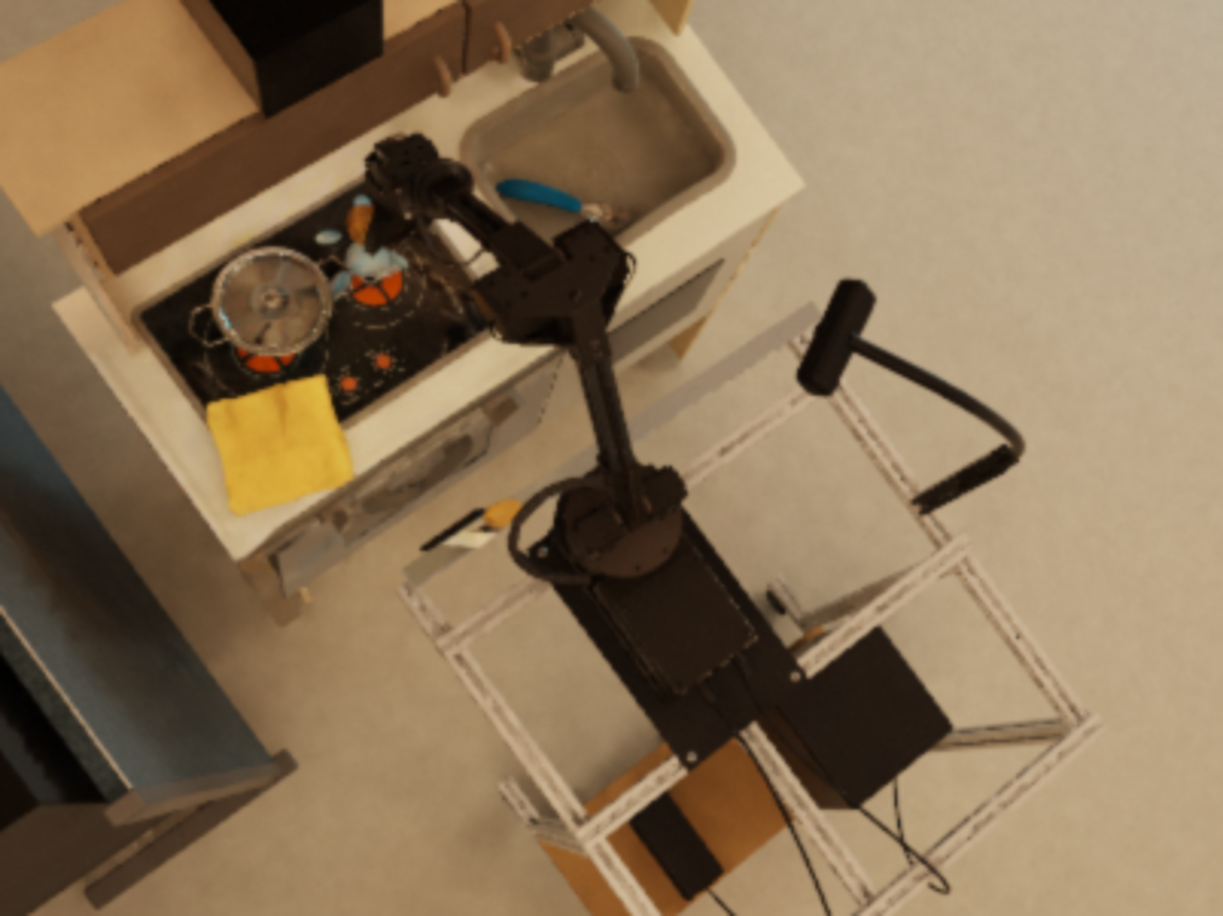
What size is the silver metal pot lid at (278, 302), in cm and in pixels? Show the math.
True size ≈ 8.1 cm
Edges: (225, 302), (319, 302)
Size in pixels = 319 - 225 = 94 px
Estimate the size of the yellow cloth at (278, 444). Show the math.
True size ≈ 10.4 cm
Edges: (222, 460), (340, 428)
Size in pixels = √((340 - 222)² + (460 - 428)²) = 122 px
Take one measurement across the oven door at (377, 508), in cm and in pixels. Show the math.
True size ≈ 34.0 cm
Edges: (277, 576), (547, 395)
Size in pixels = √((547 - 277)² + (576 - 395)²) = 325 px
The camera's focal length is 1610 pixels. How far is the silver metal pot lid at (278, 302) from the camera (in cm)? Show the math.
Distance from the camera = focal length · true size / size in pixels = 1610 · 8.1 / 94 = 138.7 cm
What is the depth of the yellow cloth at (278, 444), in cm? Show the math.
Distance from the camera = focal length · true size / size in pixels = 1610 · 10.4 / 122 = 137.2 cm
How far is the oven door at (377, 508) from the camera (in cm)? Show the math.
Distance from the camera = focal length · true size / size in pixels = 1610 · 34.0 / 325 = 168.4 cm
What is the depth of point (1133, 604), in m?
2.38
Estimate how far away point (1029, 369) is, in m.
2.42
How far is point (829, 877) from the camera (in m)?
2.19
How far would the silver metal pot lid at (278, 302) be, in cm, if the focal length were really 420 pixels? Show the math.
Distance from the camera = focal length · true size / size in pixels = 420 · 8.1 / 94 = 36.2 cm
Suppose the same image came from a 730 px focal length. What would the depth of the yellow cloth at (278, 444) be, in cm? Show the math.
Distance from the camera = focal length · true size / size in pixels = 730 · 10.4 / 122 = 62.2 cm
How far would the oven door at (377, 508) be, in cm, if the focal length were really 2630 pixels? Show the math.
Distance from the camera = focal length · true size / size in pixels = 2630 · 34.0 / 325 = 275.1 cm
